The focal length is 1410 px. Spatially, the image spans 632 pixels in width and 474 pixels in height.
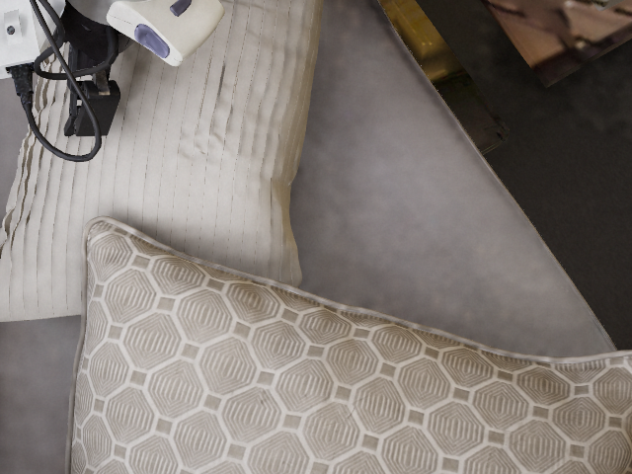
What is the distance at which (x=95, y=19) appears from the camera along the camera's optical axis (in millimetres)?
1088

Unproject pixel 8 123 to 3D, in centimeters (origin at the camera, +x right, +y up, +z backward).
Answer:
(-30.0, 11.0, -138.1)

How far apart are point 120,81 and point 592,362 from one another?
0.47 meters

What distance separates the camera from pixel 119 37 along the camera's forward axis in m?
1.12

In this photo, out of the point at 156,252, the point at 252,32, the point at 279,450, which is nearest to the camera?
the point at 279,450

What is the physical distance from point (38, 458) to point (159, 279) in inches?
9.59

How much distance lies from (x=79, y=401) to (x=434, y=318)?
0.34m

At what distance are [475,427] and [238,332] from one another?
0.20 m

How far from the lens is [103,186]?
3.996 feet

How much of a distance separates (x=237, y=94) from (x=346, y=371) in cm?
27.3

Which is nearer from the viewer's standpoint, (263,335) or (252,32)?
(263,335)

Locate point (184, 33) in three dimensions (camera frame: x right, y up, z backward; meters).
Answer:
(-0.101, 0.156, -1.085)

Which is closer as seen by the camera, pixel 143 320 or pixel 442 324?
pixel 143 320

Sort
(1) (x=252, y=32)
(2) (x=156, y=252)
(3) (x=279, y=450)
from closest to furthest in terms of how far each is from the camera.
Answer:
(3) (x=279, y=450) → (2) (x=156, y=252) → (1) (x=252, y=32)

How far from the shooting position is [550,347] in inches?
52.57

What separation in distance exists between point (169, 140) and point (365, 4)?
13.46 inches

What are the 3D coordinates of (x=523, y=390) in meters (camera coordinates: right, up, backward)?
(0.172, -0.127, -1.170)

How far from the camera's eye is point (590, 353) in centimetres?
134.6

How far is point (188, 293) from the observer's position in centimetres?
114.5

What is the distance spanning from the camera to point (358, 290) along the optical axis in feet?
4.34

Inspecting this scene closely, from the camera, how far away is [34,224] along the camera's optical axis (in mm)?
1230

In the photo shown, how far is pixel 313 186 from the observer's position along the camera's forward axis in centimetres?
135.6

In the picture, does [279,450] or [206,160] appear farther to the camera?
[206,160]
